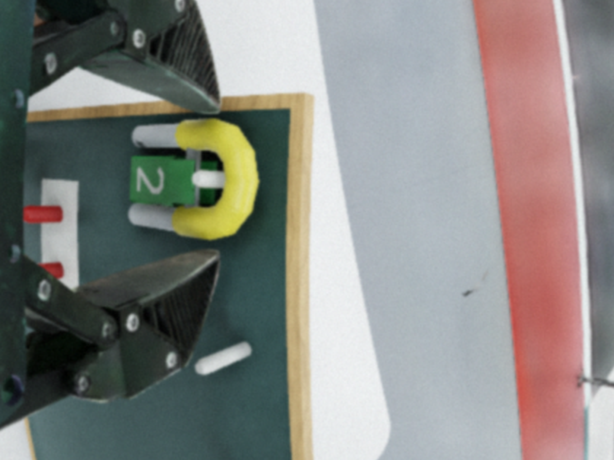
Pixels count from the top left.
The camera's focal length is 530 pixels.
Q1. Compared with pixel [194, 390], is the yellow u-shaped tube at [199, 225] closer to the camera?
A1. Yes

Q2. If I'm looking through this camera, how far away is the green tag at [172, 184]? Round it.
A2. 21cm

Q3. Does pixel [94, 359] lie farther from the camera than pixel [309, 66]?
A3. No

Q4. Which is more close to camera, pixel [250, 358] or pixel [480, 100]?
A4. Pixel [250, 358]

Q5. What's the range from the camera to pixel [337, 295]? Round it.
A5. 49cm

